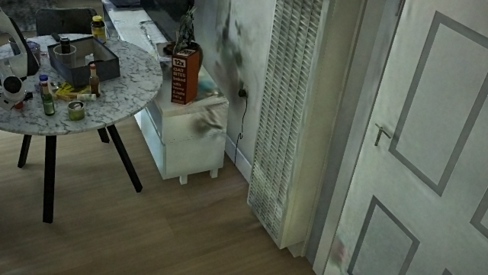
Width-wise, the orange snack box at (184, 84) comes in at 0.16 meters.
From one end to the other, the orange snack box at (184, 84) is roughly 0.32 meters.
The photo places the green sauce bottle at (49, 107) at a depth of 2.34 meters.
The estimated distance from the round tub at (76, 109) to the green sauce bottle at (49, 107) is 0.14 meters.
